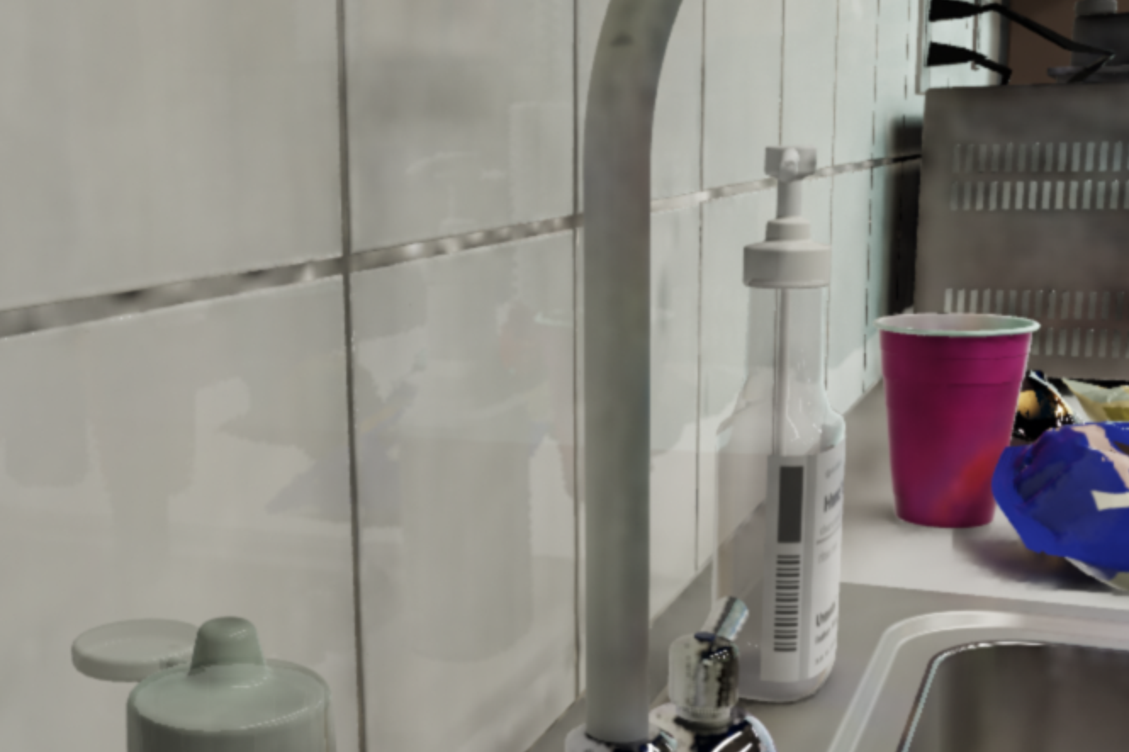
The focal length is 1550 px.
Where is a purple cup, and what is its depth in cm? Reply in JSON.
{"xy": [948, 459], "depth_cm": 90.3}
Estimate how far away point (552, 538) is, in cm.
61.0
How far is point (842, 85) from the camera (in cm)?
115.8
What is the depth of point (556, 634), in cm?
62.1
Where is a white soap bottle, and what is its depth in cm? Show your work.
Position in the image: (768, 488)
Edges: (773, 700), (788, 146)
Apparent size = sqrt((788 - 773)^2 + (700 - 146)^2) = 554 px
True size: about 22.1 cm
Depth = focal length * true size / apparent size = 1550 * 22.1 / 554 = 61.8 cm
